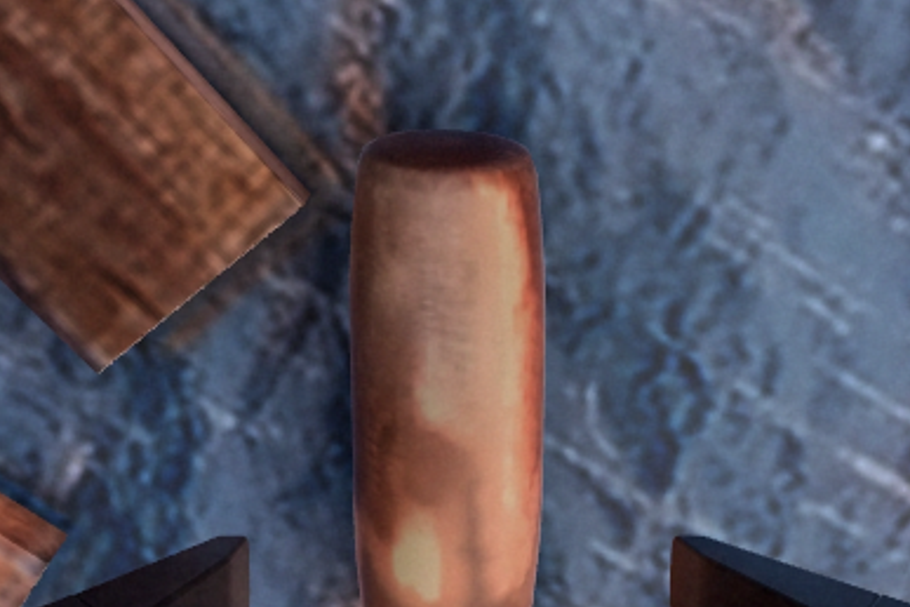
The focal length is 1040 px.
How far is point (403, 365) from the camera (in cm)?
16.4
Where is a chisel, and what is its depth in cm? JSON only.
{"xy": [478, 464], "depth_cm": 16.6}
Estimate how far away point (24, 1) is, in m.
0.171
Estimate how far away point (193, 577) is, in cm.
11.5
